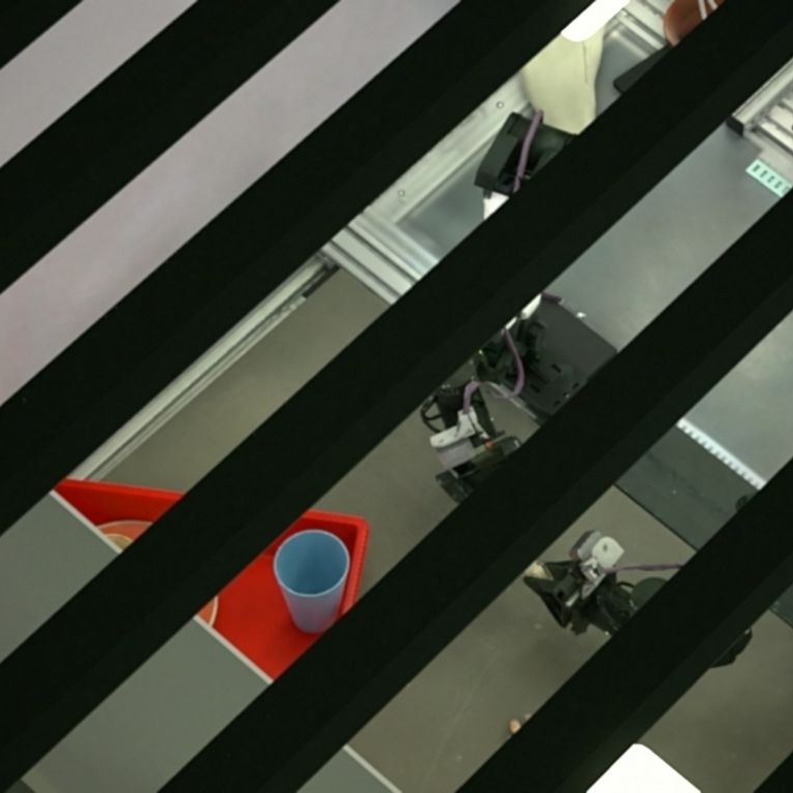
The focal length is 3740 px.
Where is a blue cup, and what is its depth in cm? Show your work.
Pixel: (318, 559)
Opposite edges: (274, 571), (342, 588)
Apparent size = √((342 − 274)² + (588 − 571)²) = 70 px
Actual size ≈ 8.4 cm
Depth = focal length × actual size / apparent size = 3740 × 8.4 / 70 = 448.8 cm
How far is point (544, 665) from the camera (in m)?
4.558
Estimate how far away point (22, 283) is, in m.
4.322
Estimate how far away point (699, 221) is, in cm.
487.4
